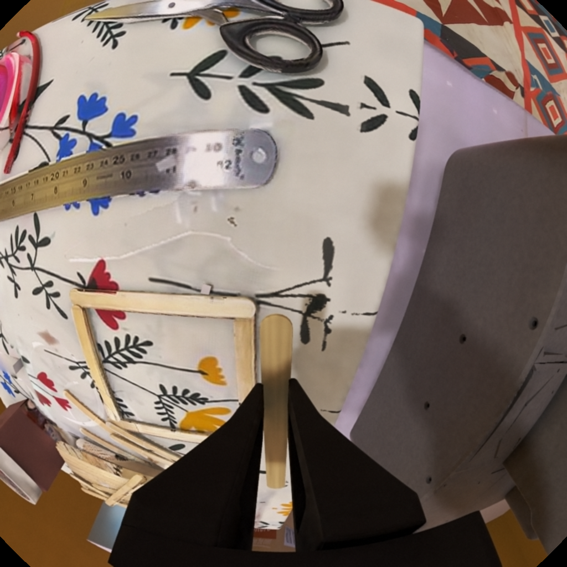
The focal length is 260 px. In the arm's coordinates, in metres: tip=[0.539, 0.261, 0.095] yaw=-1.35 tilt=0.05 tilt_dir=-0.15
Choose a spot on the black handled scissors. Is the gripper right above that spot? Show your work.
Black handled scissors: at (243, 32)
Spot straight below the gripper: (276, 347)
Error right in the picture ≈ -0.019 m
Error up in the picture ≈ 0.163 m
Picture right, in the arm's axes = (cos(yaw), sin(yaw)) = (cos(-1.35), sin(-1.35)) = (0.219, -0.976)
Picture up, in the arm's axes = (-sin(yaw), cos(yaw)) = (0.976, 0.219)
Move = error right × picture right + error up × picture up = -0.019 × (0.219, -0.976) + 0.163 × (0.976, 0.219) = (0.155, 0.054) m
New position = tip + move = (0.539, 0.261) + (0.155, 0.054) = (0.694, 0.315) m
Length of the move = √(0.155² + 0.054²) = 0.164 m
Lined up (within 0.02 m)? 0.164 ≥ 0.02, so no
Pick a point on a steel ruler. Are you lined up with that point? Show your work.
Steel ruler: at (113, 165)
Spot straight below the gripper: (276, 347)
Error right in the picture ≈ -0.085 m
Error up in the picture ≈ 0.100 m
Picture right, in the arm's axes = (cos(yaw), sin(yaw)) = (cos(-1.35), sin(-1.35)) = (0.219, -0.976)
Picture up, in the arm's axes = (-sin(yaw), cos(yaw)) = (0.976, 0.219)
Move = error right × picture right + error up × picture up = -0.085 × (0.219, -0.976) + 0.100 × (0.976, 0.219) = (0.079, 0.105) m
New position = tip + move = (0.539, 0.261) + (0.079, 0.105) = (0.618, 0.366) m
Length of the move = √(0.079² + 0.105²) = 0.131 m
Lined up (within 0.02 m)? 0.131 ≥ 0.02, so no
